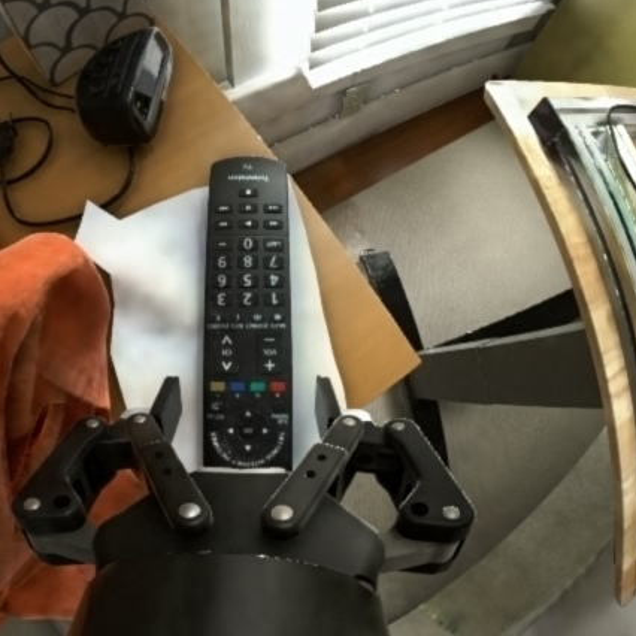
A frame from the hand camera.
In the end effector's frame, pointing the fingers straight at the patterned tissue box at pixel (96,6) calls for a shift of 5 inches to the left and 10 inches up.
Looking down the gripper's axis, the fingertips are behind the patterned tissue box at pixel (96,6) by 4 inches.
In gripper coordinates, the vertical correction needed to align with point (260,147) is 5 inches up.
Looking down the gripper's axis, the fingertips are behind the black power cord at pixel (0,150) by 4 inches.
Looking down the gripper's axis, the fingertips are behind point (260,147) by 4 inches.
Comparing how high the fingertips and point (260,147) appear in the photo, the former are lower.
